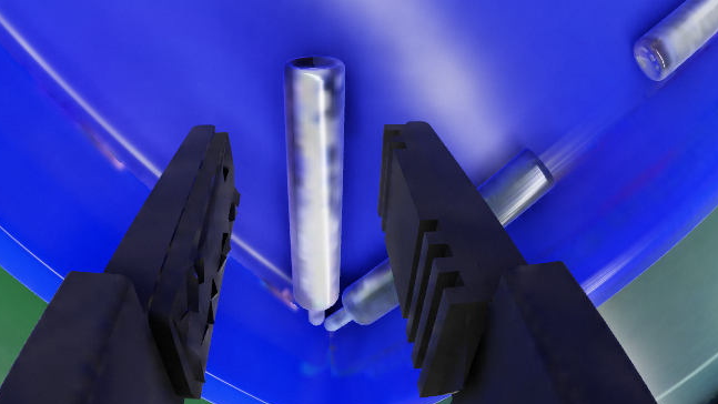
To bring the fingertips to the spot at pixel 468,79, the gripper must move 0.032 m to the right, 0.009 m up and 0.019 m forward.
The forward distance from the fingertips along the gripper's axis to the cylinder at pixel 313,152 is 0.007 m.
